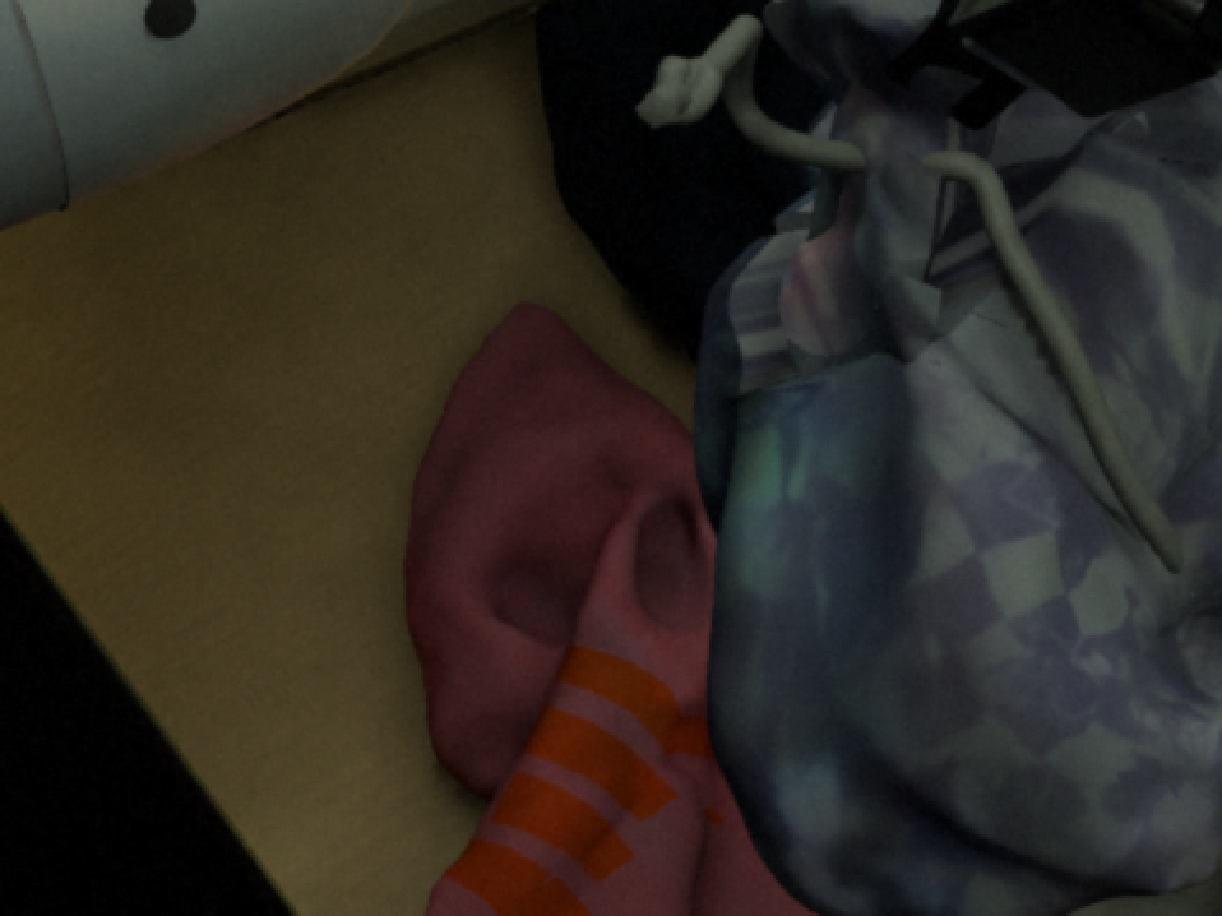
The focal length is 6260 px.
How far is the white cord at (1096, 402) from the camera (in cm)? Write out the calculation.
Physical size: about 9.0 cm
Opposite edges: (949, 150), (1183, 550)
Apparent size = sqrt((1183 - 949)^2 + (550 - 150)^2) = 463 px
Depth = focal length * physical size / apparent size = 6260 * 9.0 / 463 = 121.7 cm
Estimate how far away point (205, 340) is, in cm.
163.3
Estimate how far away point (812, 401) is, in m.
1.199
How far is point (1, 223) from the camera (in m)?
0.869
